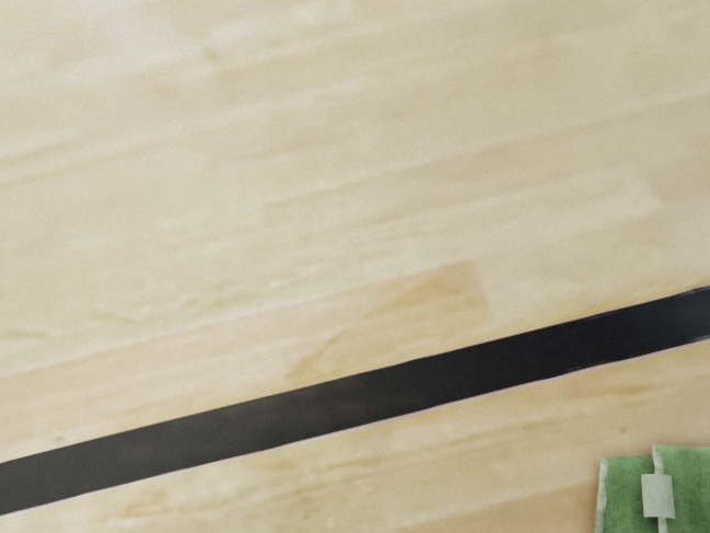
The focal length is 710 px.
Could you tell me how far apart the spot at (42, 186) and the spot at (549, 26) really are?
0.526 m
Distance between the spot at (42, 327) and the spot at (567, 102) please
0.476 m
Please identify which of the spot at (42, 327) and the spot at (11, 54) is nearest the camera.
the spot at (42, 327)
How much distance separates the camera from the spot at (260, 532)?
0.401 m
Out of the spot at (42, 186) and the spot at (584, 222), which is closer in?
the spot at (584, 222)
